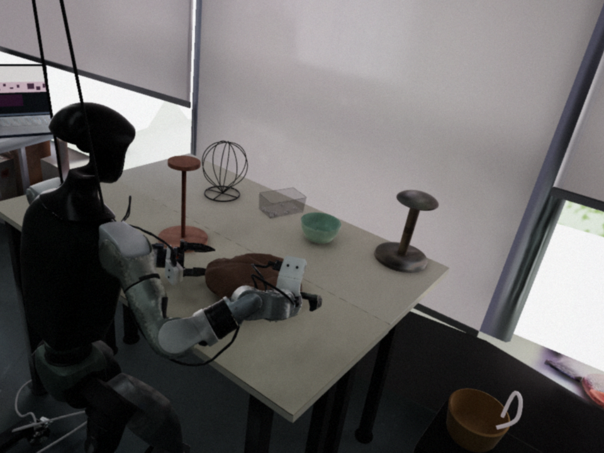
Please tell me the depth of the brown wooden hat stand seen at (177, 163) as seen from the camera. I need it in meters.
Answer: roughly 1.38 meters
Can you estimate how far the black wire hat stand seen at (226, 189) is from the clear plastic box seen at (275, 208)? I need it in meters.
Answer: roughly 0.22 meters
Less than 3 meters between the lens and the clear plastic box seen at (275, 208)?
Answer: yep
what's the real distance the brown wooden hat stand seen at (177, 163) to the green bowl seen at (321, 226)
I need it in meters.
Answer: roughly 0.52 meters
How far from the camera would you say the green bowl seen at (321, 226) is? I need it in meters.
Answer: roughly 1.67 meters
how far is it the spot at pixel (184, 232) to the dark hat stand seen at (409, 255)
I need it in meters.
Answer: roughly 0.69 meters
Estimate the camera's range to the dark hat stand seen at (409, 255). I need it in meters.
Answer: roughly 1.58 meters
